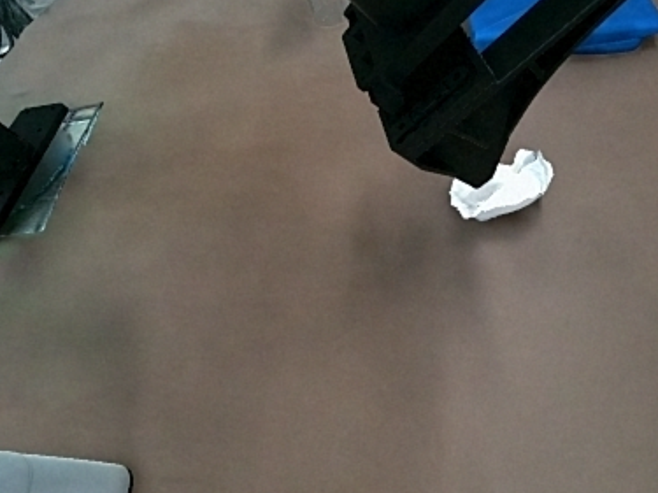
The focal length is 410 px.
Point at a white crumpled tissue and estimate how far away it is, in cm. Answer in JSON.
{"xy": [527, 183], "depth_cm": 29.9}
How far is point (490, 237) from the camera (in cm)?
33.6
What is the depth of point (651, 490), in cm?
23.4
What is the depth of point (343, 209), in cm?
38.0
